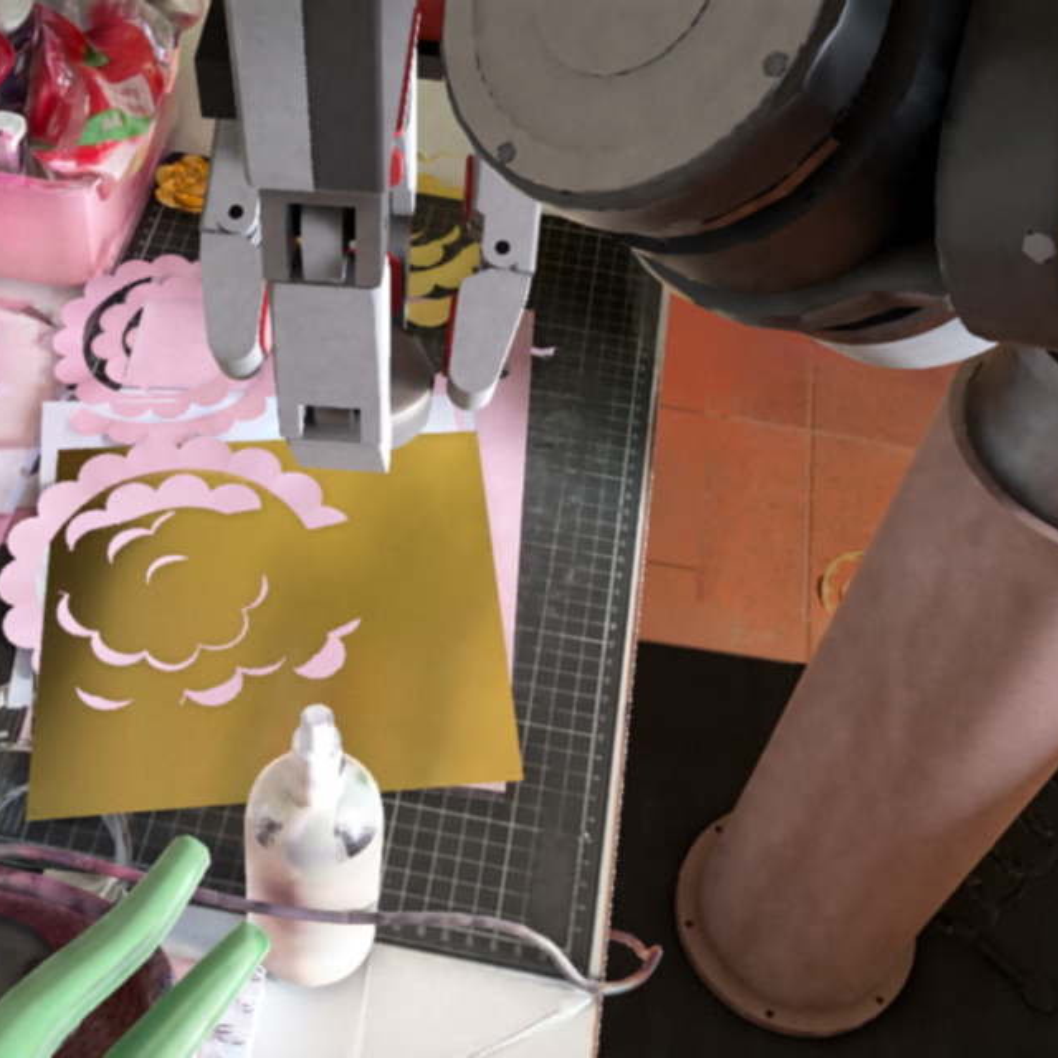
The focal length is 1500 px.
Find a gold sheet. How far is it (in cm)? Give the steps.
Pixel: (425, 615)
Edges: (41, 638), (499, 601)
Size in pixels = sqrt((499 - 41)**2 + (638 - 601)**2) = 459 px
Physical size ~ 21.5 cm
Depth = focal length * physical size / size in pixels = 1500 * 21.5 / 459 = 70.3 cm
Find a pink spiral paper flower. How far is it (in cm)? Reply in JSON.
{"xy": [202, 450], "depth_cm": 75.9}
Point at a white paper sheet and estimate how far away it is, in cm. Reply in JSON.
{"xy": [55, 414], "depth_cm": 77.1}
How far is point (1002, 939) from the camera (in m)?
1.20
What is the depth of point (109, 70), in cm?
79.8
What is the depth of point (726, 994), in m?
1.15
